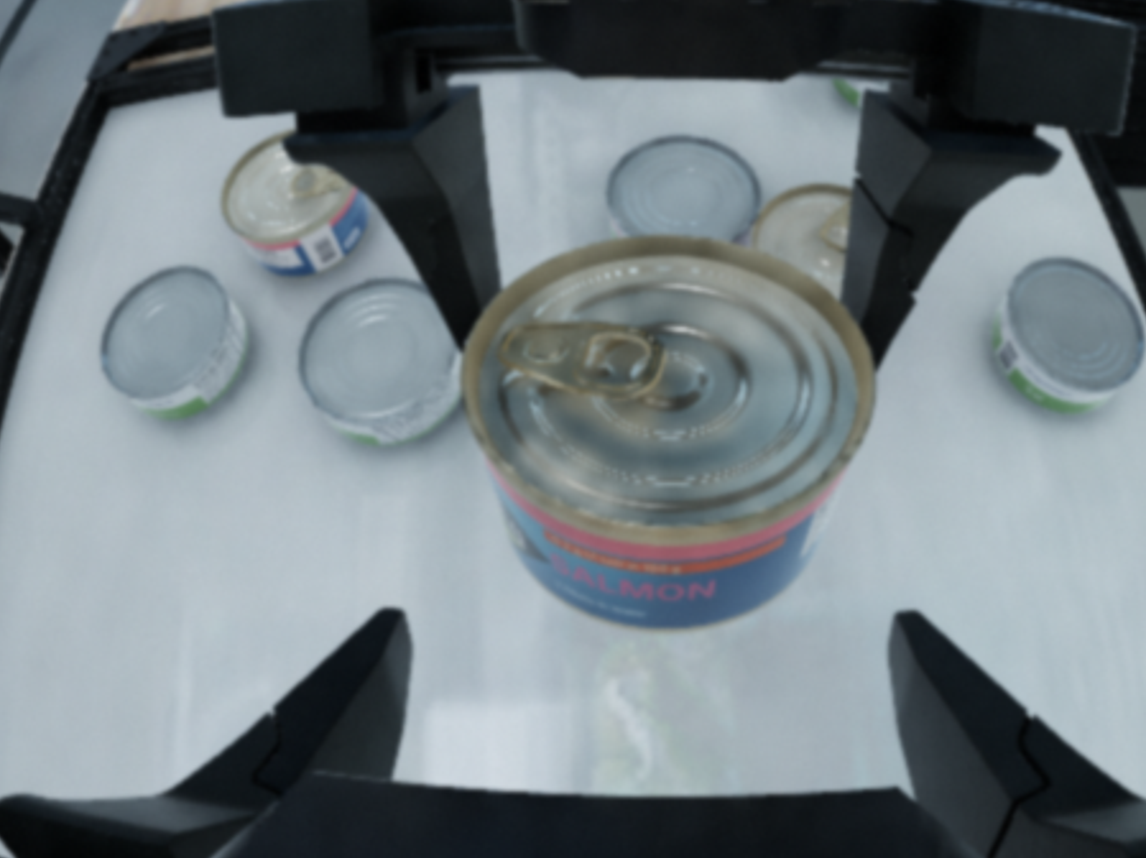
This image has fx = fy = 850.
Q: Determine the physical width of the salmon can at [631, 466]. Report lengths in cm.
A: 8.3
